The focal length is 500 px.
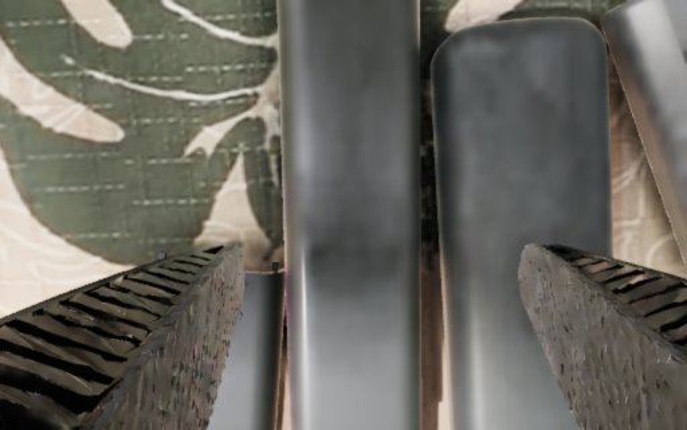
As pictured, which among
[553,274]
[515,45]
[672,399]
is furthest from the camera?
[515,45]

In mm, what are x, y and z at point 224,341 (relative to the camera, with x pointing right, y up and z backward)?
(-20, -22, -85)

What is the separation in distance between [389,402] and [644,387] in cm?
8.7

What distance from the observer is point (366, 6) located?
0.13 metres

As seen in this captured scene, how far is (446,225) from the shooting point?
137 millimetres

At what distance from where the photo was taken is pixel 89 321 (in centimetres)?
6.3

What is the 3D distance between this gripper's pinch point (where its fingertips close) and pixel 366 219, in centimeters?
3.1

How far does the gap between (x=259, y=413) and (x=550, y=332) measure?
0.10m

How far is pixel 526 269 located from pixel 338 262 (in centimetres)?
5.2

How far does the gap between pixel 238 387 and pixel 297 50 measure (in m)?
0.10

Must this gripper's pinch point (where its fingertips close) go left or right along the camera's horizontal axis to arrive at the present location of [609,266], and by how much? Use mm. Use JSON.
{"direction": "right", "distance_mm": 35}

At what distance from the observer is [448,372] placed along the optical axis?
147 mm

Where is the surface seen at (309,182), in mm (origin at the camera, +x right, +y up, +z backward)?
(-9, 9, -131)

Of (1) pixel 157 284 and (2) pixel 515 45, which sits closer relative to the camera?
(1) pixel 157 284

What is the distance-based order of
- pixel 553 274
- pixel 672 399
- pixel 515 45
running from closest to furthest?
pixel 672 399, pixel 553 274, pixel 515 45

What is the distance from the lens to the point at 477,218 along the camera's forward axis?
0.13 meters

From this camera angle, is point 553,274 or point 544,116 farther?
point 544,116

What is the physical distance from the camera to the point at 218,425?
0.15m

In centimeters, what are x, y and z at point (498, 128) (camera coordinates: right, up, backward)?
(3.9, 2.2, -12.7)

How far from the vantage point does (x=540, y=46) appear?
4.89 inches

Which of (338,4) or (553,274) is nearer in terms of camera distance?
(553,274)

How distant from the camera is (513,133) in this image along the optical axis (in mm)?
127

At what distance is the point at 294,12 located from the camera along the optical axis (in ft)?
0.41

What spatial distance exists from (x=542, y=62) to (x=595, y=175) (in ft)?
0.10

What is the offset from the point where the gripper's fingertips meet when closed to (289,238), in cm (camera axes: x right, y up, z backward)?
(-2.2, 0.2, -3.3)

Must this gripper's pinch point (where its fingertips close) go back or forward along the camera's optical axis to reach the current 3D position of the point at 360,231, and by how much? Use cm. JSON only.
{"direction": "forward", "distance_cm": 3.0}

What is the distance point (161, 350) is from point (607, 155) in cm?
11.9
